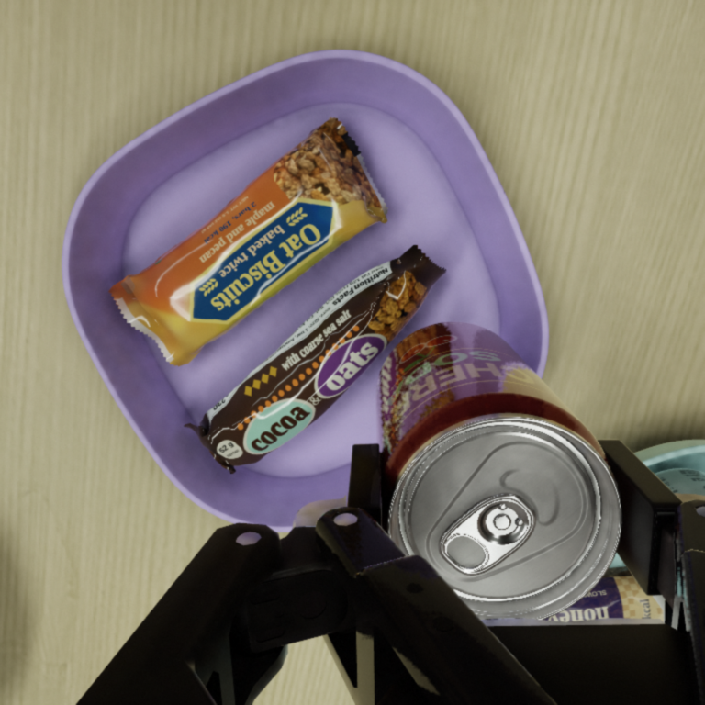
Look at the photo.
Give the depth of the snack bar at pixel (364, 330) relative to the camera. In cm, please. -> 24.5cm.
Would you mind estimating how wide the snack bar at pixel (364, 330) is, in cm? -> 3.3cm.
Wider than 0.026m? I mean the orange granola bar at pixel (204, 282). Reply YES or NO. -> YES.
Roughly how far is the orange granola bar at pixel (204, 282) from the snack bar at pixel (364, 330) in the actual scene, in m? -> 0.069m.
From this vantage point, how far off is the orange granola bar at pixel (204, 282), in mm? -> 250mm.
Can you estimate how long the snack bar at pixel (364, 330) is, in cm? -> 12.6cm.
